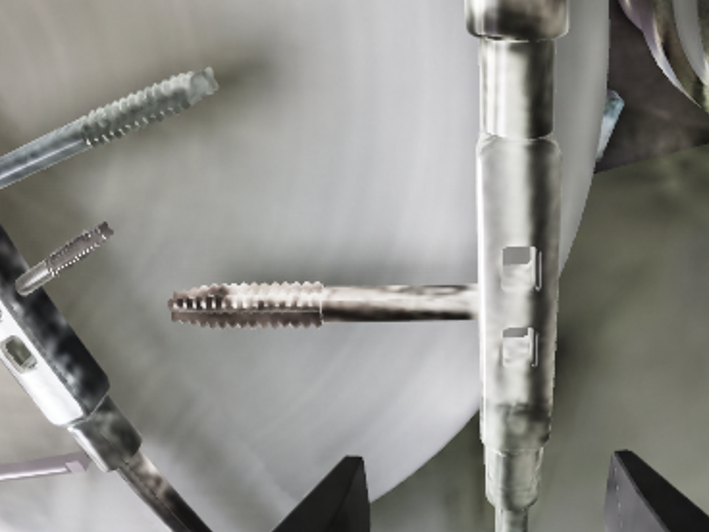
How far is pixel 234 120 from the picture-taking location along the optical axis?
0.367 feet

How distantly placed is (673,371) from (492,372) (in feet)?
1.12

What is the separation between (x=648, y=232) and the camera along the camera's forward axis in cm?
57.5

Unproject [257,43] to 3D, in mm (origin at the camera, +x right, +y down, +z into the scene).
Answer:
(-15, -33, 106)

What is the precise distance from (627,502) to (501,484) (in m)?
0.04

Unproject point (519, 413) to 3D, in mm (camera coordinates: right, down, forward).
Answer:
(27, 25, 116)

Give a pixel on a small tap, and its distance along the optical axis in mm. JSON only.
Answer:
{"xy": [162, 106], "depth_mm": 105}

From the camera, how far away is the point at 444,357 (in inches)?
4.98

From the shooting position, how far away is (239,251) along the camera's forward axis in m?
0.12

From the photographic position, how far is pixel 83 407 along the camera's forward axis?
0.13 metres

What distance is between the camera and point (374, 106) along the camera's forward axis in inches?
4.25

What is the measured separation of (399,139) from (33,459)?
0.11 meters

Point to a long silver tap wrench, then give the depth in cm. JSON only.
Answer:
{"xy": [525, 214], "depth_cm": 10.0}

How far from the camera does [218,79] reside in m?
0.11

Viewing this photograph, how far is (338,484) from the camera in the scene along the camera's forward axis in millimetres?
94
